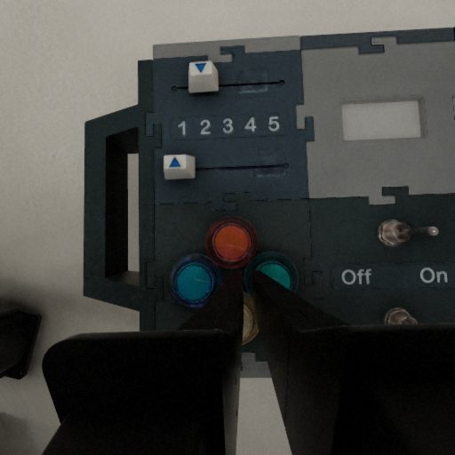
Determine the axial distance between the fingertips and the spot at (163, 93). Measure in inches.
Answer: 2.6
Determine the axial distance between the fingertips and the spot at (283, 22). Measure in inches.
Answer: 7.5
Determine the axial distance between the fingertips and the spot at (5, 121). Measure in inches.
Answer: 6.5
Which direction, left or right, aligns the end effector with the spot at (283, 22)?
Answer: right
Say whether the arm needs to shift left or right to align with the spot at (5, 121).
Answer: left
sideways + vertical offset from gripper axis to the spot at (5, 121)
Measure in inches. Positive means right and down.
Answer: (-10.2, -4.1)
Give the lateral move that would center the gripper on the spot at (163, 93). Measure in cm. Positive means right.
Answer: -5.2
